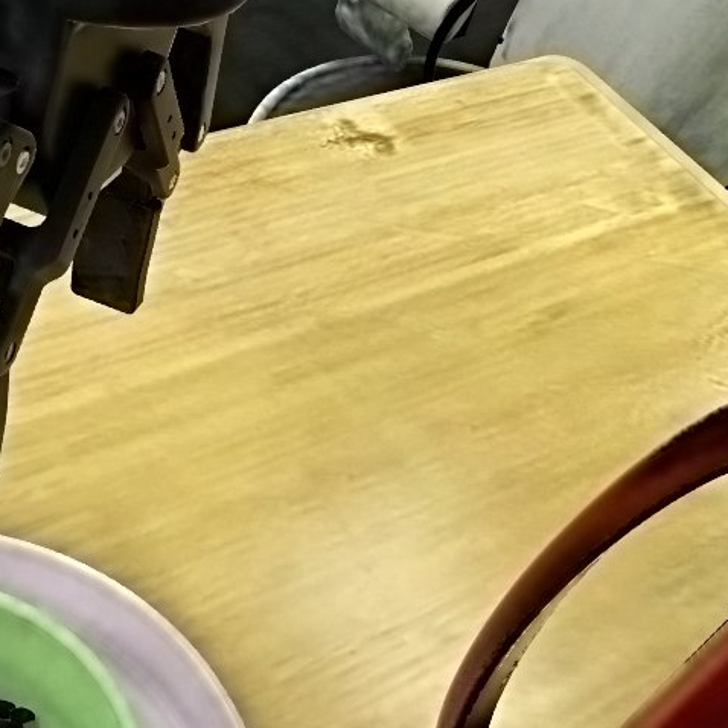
Q1. How far off is point (285, 600) from whoever took this picture? No need to be exact.
A1. 50 centimeters

Q2. distance camera point (477, 140)
No need to be exact.
A2. 77 centimeters

Q3. Measure point (285, 600) to point (477, 140), straight line. No need to be exact.
A3. 37 centimeters

Q4. In terms of depth, which comes first from the camera: point (104, 300) or point (223, 197)?
A4. Point (104, 300)

Q5. I'm trying to tell which is farther from the camera, point (486, 626) or point (125, 369).
A5. Point (125, 369)

